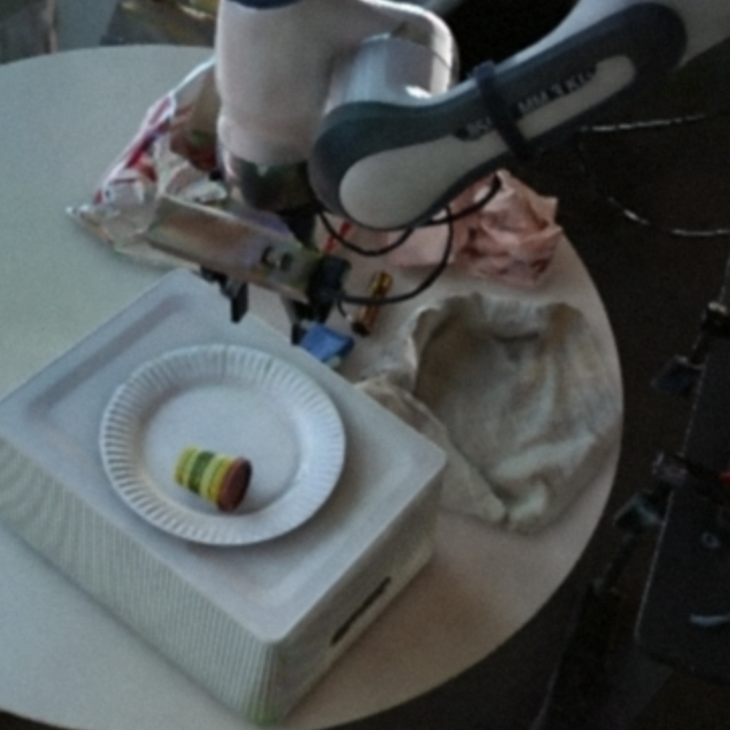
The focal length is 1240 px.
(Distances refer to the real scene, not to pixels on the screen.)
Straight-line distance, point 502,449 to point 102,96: 0.72 m.
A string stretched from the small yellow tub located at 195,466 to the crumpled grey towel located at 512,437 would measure 0.44 m.
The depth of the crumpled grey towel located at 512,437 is 1.39 m.
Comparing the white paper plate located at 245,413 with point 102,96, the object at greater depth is point 102,96.
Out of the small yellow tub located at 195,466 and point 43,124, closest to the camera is the small yellow tub located at 195,466.
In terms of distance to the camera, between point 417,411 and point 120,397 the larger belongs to point 417,411.
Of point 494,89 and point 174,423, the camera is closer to point 494,89.
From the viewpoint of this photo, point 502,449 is 1.37 m away.
